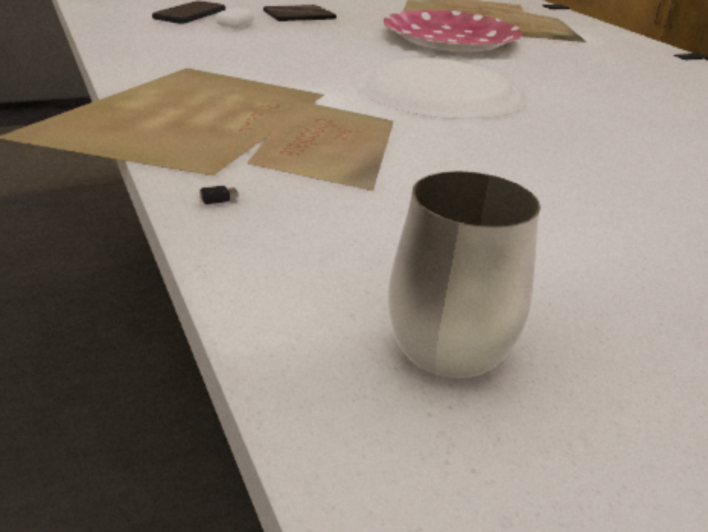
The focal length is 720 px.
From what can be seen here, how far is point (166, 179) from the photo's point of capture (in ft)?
2.180

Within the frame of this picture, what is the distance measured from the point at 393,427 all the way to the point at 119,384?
1.497 metres

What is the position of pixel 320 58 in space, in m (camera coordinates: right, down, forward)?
(-0.049, -0.299, 1.043)

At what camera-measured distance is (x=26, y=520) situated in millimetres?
1409

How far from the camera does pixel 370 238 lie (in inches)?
23.40

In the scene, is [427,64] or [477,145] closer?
[477,145]

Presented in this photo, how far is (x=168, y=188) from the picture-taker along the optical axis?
649mm

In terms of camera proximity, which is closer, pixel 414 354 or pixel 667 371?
pixel 414 354

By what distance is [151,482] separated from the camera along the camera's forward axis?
151.2 centimetres

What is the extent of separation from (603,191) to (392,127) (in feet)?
0.801

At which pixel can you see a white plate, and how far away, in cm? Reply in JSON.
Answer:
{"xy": [468, 81], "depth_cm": 93.2}

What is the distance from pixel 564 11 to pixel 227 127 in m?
0.948

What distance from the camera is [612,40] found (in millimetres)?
1266

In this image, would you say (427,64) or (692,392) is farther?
(427,64)

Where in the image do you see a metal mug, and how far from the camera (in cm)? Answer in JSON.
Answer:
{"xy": [445, 244], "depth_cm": 39.2}

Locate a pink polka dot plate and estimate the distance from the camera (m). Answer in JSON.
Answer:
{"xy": [454, 28], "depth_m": 1.253}

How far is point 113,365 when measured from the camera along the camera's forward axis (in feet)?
5.991

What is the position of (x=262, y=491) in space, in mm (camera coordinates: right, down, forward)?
(-47, 115, 366)

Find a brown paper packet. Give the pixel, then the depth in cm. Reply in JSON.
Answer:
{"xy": [154, 110], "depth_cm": 80.5}

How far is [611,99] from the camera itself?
3.174ft

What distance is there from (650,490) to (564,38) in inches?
39.85
